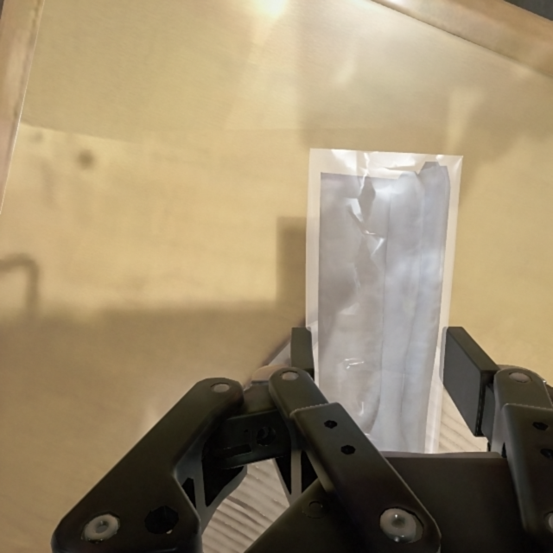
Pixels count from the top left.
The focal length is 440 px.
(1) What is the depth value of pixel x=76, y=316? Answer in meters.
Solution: 0.246 meters
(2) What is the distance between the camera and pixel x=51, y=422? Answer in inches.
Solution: 10.4 inches
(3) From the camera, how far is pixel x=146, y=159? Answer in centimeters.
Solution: 22.3 centimeters
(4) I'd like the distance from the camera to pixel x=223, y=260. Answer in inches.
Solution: 9.2 inches
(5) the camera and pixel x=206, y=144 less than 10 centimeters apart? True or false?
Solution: false
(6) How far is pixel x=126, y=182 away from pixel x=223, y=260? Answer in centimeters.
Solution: 6.3 centimeters
